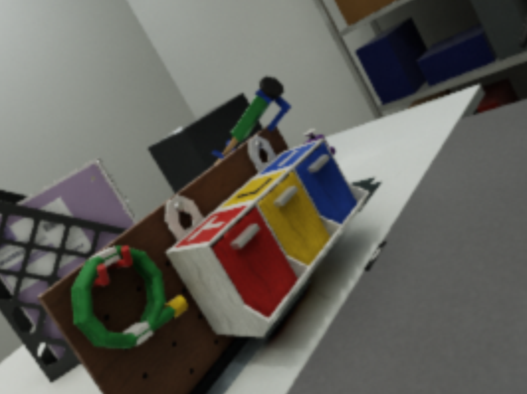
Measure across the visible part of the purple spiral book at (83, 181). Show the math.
Physical size: about 8.7 cm
Opposite edges: (76, 217), (88, 162)
Size in pixels = sqrt((88 - 76)^2 + (217 - 162)^2) = 56 px
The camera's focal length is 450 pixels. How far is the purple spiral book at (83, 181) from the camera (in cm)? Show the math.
Depth = focal length * physical size / size in pixels = 450 * 8.7 / 56 = 69.9 cm
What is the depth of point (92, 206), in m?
0.696
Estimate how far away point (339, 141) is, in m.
1.128
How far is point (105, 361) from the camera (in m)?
0.408
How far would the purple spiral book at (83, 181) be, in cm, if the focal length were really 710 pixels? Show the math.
Depth = focal length * physical size / size in pixels = 710 * 8.7 / 56 = 110.3 cm
